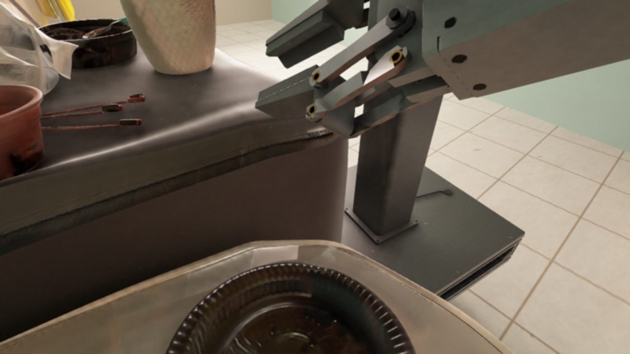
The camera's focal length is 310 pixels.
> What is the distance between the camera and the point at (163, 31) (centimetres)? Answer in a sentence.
From the viewpoint of this photo, the point at (163, 31) is 49.6 cm away.
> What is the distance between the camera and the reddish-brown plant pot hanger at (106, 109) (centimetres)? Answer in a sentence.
From the viewpoint of this photo, the reddish-brown plant pot hanger at (106, 109) is 40.6 cm away.
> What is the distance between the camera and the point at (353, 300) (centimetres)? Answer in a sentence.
From the viewpoint of this photo, the point at (353, 300) is 26.8 cm away.
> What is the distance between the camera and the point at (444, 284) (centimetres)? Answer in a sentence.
From the viewpoint of this photo, the point at (444, 284) is 81.1 cm away.
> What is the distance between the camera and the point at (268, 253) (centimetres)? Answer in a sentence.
From the viewpoint of this photo, the point at (268, 253) is 34.1 cm away.
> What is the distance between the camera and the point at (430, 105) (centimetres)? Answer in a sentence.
From the viewpoint of this photo, the point at (430, 105) is 71.5 cm away.
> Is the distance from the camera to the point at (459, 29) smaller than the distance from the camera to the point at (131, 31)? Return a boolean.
True
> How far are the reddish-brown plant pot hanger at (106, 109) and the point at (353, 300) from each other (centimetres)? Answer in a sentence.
The Euclidean distance from the reddish-brown plant pot hanger at (106, 109) to the point at (353, 300) measures 39.2 cm.
